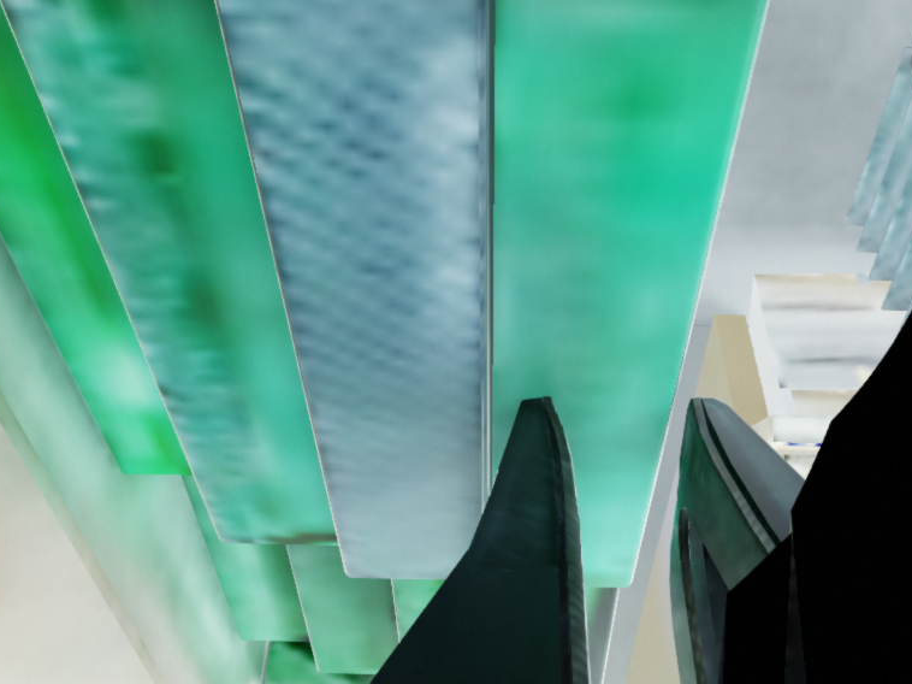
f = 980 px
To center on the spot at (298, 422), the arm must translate left.
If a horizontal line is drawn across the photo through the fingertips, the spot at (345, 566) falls below it.
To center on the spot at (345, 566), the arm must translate left.
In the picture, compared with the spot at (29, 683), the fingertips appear higher.
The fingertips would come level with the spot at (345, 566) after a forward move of 1.4 centimetres.
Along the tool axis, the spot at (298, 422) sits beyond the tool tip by 1.5 centimetres.
